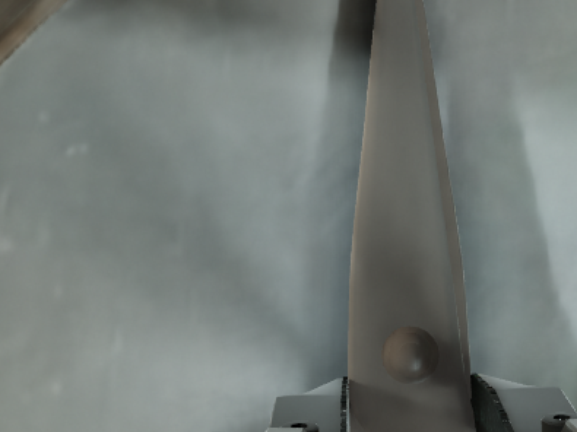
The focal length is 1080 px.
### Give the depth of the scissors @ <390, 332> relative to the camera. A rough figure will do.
Its depth is about 22 cm.

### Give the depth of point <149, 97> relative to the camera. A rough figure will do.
Its depth is about 25 cm.

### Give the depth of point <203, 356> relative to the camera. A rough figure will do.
Its depth is about 24 cm.

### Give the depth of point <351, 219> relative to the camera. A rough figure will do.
Its depth is about 24 cm.

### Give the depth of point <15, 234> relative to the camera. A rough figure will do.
Its depth is about 24 cm.

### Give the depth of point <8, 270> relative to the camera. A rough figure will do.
Its depth is about 24 cm.

